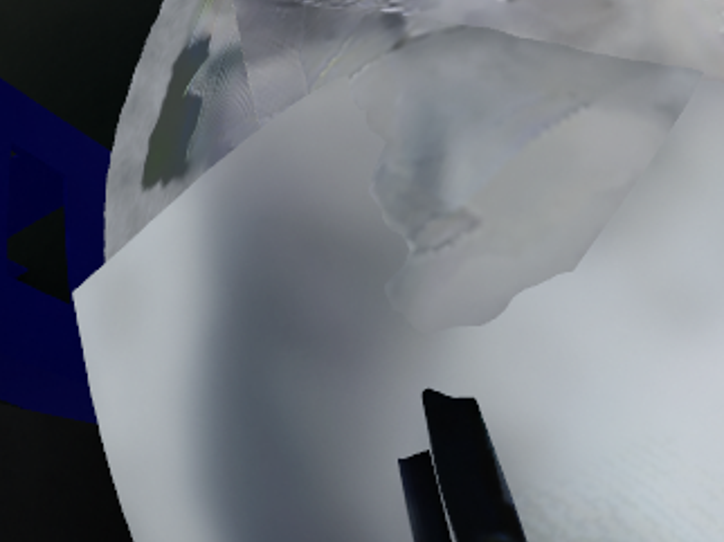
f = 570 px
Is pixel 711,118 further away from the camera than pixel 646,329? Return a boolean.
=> true
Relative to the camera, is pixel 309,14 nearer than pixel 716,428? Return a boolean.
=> false
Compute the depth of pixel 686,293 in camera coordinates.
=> 133mm
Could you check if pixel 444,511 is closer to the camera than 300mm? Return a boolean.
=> true
